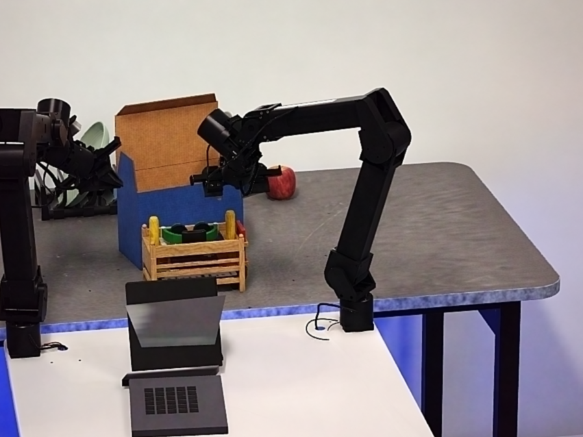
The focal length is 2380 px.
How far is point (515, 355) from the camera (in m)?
4.619
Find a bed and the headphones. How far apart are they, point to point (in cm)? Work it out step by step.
Bed: at (148, 265), depth ≈ 446.8 cm
Headphones: at (204, 233), depth ≈ 446.5 cm
Offset in the image plane ≈ 12.0 cm
Depth offset = 446.8 − 446.5 = 0.3 cm
Straight-line distance = √(offset in the image plane² + depth offset²) = √(12.0² + 0.3²) = 12.0 cm
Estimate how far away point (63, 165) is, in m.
4.386
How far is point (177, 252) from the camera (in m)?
4.443
